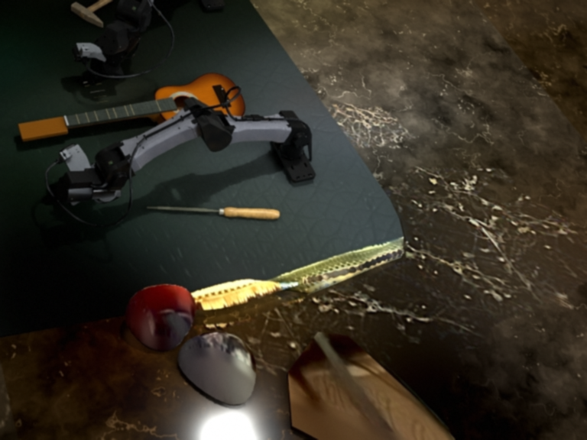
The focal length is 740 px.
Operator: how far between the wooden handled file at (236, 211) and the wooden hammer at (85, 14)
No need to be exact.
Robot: 3 feet.
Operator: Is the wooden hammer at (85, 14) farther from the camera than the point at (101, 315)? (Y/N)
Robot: Y.
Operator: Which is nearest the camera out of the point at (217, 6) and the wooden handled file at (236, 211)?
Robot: The wooden handled file at (236, 211).
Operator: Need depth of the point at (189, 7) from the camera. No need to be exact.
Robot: 8 feet.
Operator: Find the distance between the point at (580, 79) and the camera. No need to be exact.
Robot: 8 feet.
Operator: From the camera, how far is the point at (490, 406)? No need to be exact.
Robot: 6 feet.
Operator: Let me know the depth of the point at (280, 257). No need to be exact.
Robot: 6 feet.
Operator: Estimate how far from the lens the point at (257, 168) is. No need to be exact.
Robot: 7 feet.
